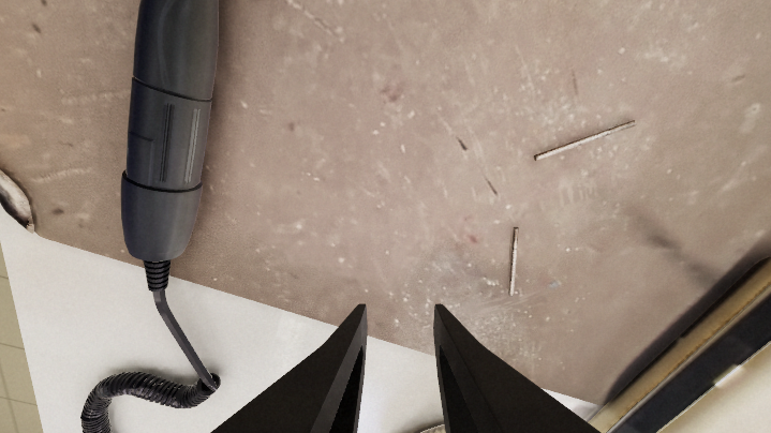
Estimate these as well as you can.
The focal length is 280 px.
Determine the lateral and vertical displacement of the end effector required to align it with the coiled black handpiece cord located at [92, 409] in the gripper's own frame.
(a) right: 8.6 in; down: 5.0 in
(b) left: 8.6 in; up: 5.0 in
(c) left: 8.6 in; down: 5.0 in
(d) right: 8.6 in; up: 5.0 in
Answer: c
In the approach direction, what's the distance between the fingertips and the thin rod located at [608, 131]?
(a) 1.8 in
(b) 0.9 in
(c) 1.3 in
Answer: a
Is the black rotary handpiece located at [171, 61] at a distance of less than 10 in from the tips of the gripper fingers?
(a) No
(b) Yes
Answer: b
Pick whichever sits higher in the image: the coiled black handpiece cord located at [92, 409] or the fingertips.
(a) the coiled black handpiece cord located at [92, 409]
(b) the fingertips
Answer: b
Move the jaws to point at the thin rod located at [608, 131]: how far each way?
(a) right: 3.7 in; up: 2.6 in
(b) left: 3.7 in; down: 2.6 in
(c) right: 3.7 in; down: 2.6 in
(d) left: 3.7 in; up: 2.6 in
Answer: a
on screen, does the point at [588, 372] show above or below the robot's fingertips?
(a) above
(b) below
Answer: b
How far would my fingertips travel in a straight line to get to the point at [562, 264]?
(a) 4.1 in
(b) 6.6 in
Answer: a
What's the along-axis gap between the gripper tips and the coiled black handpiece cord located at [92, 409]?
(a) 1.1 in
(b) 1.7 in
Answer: b
